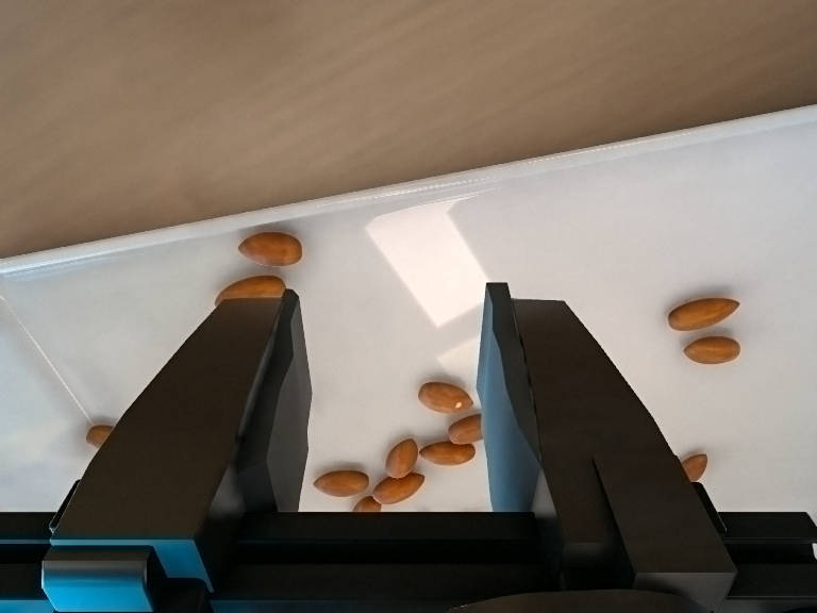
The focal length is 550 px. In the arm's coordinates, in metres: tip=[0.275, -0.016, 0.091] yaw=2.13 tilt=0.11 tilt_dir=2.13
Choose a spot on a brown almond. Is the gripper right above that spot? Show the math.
Brown almond: at (350, 484)
Where the gripper would land: (373, 200)
Error right in the picture ≈ -0.012 m
Error up in the picture ≈ -0.116 m
Picture right, in the arm's axes = (cos(yaw), sin(yaw)) = (cos(2.13), sin(2.13)) = (-0.531, 0.848)
Picture up, in the arm's axes = (-sin(yaw), cos(yaw)) = (-0.848, -0.531)
Move = error right · picture right + error up · picture up = -0.012 · (-0.531, 0.848) + (-0.116) · (-0.848, -0.531) = (0.105, 0.051) m
Target = tip + move = (0.275, -0.016) + (0.105, 0.051) = (0.380, 0.035) m
Length of the move = √(0.105² + 0.051²) = 0.117 m
Lined up (within 0.02 m)? 0.117 ≥ 0.02, so no
